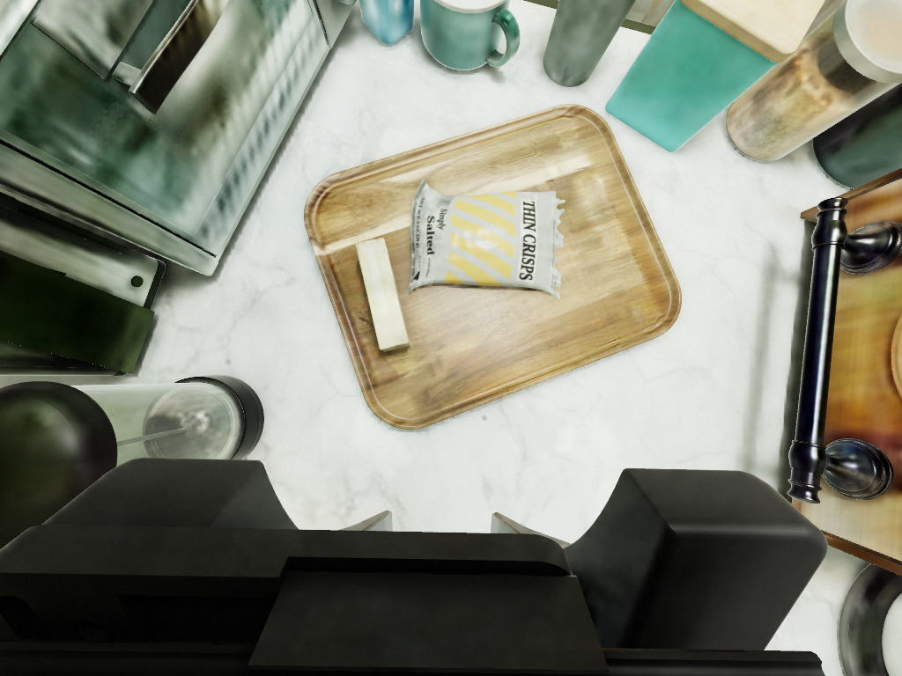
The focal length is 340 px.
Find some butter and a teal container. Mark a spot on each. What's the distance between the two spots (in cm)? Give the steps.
Butter: at (383, 273), depth ≈ 36.0 cm
Teal container: at (679, 94), depth ≈ 38.5 cm
Offset in the image plane ≈ 39.0 cm
Depth offset = 38.5 − 36.0 = 2.5 cm
Straight-line distance = √(offset in the image plane² + depth offset²) = √(39.0² + 2.5²) = 39.1 cm
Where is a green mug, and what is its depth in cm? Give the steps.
Location: (472, 49)
Edges: (470, 13), (470, 69)
Size in pixels = 69 − 13 = 56 px
True size ≈ 6.5 cm
Depth = focal length × true size ÷ size in pixels = 340 × 6.5 ÷ 56 = 39.5 cm
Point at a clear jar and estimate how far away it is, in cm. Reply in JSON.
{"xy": [835, 88], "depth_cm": 35.0}
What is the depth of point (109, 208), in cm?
25.9
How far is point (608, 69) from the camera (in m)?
0.459
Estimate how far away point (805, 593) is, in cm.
39.5
